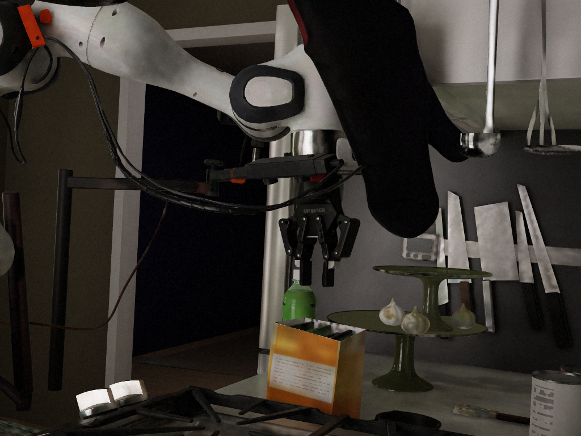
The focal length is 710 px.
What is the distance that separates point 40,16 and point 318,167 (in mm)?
463

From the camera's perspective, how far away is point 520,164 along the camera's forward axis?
1.523 metres

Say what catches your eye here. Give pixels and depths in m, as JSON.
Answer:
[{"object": "knife", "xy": [529, 292], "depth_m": 1.493}, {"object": "white timer", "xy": [422, 246], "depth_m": 1.582}, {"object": "black oven mitt", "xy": [400, 122], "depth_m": 0.919}, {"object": "green glass cake stand", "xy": [432, 283], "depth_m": 1.311}]

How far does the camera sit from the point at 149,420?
985 millimetres

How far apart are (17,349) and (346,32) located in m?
1.048

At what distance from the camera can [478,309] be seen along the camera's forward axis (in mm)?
1555

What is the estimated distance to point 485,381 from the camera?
1.412 meters

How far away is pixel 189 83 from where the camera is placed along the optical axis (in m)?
1.138

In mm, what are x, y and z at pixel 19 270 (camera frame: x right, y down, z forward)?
(-570, 110, 1485)

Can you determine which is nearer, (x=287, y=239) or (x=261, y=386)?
(x=287, y=239)

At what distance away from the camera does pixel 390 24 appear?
908 millimetres

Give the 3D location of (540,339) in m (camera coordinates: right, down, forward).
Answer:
(0.530, 0.257, 1.496)

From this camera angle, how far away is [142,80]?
1091 millimetres

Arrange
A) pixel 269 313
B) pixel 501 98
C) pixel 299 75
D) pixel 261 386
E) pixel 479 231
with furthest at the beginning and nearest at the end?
1. pixel 269 313
2. pixel 479 231
3. pixel 261 386
4. pixel 501 98
5. pixel 299 75

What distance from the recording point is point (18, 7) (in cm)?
100.4

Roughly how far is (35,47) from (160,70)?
0.183 m

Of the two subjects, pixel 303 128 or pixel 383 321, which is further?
pixel 383 321

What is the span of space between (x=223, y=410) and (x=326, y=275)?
277mm
